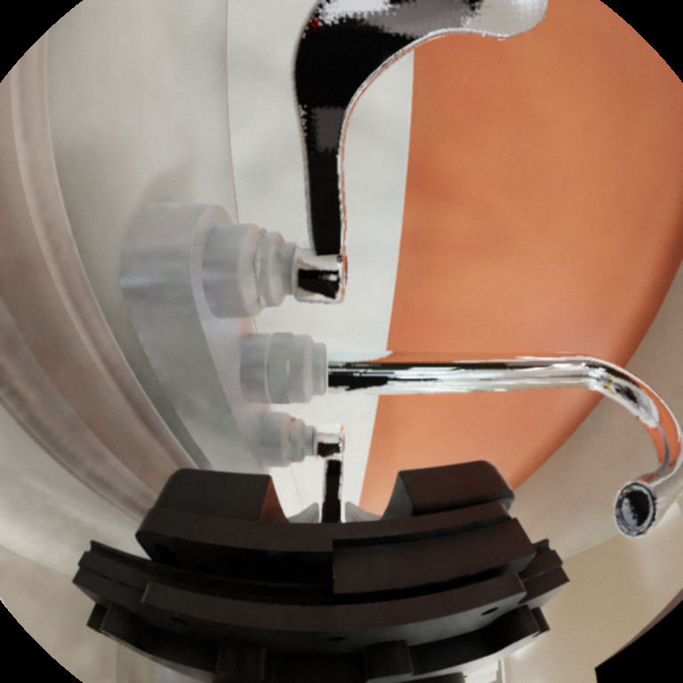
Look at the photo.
(1) Distance from the point at 306,501 to the point at 424,299, in inches? Roughly is fine. Number only.
Solution: 16
(2) Distance from the faucet handle at 326,435 to the faucet spout at 569,370, in inches? Roughly is fine. Number only.
Solution: 5
(3) Distance from the point at 493,458 to the point at 118,326, in inches? Roughly is fine. Number only.
Solution: 20
